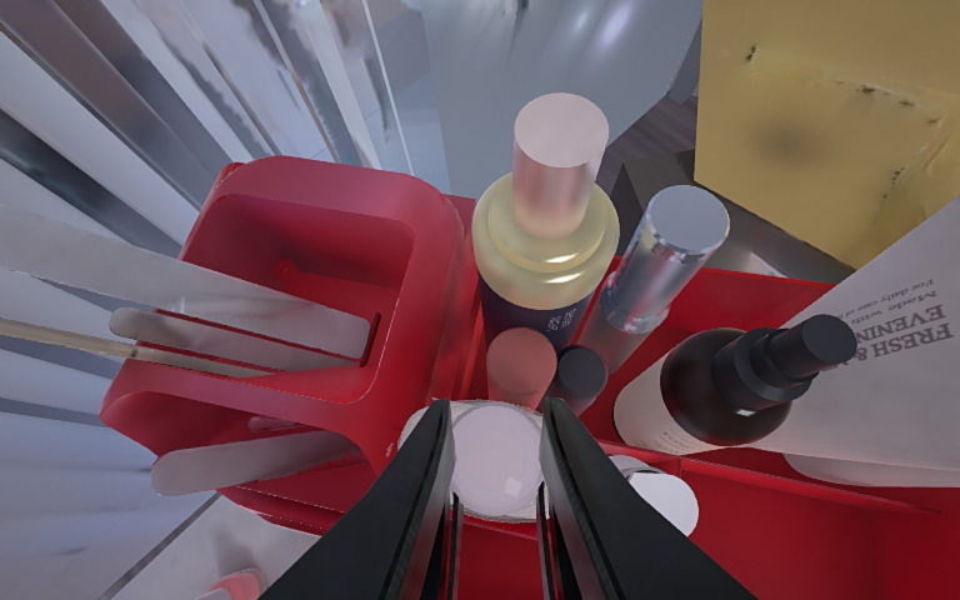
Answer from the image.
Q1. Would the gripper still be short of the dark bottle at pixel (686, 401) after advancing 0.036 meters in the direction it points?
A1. Yes

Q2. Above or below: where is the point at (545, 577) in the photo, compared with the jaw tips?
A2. Below

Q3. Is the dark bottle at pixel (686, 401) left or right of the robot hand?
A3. Right

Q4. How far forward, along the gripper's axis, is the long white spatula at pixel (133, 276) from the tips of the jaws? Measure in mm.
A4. Approximately 80 millimeters

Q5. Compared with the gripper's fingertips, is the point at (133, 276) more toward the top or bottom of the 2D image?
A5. Top

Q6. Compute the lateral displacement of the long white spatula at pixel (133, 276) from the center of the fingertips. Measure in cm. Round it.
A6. Left 13 centimeters

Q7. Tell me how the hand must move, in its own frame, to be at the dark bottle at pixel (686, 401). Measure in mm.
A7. Right 69 millimeters / down 42 millimeters / forward 51 millimeters

